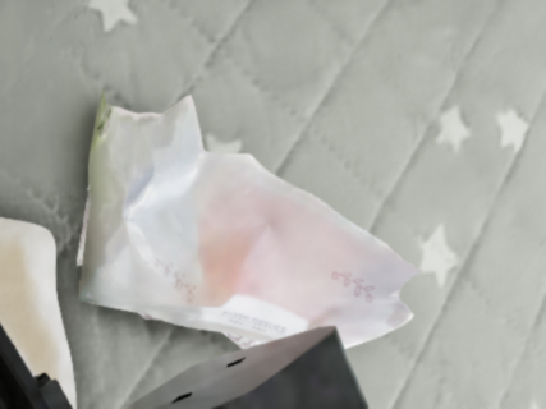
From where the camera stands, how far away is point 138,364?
347mm

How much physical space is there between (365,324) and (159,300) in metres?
0.082

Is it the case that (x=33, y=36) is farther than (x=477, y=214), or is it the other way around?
(x=477, y=214)

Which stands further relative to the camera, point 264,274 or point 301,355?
point 264,274

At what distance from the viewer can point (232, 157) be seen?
0.316m

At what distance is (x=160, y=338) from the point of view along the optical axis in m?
0.354

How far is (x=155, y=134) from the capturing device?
31.9 cm

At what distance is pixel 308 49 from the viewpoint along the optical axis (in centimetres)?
42.6

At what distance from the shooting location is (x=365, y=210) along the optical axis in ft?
1.394

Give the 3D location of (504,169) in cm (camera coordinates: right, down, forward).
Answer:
(11.7, -1.8, 48.5)

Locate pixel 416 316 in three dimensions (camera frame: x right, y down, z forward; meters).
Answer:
(0.064, 0.050, 0.429)

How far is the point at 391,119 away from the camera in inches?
17.57

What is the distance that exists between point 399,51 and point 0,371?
340mm

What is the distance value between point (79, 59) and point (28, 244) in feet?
0.272

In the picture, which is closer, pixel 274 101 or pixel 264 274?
pixel 264 274

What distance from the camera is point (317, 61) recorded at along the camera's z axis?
0.427m
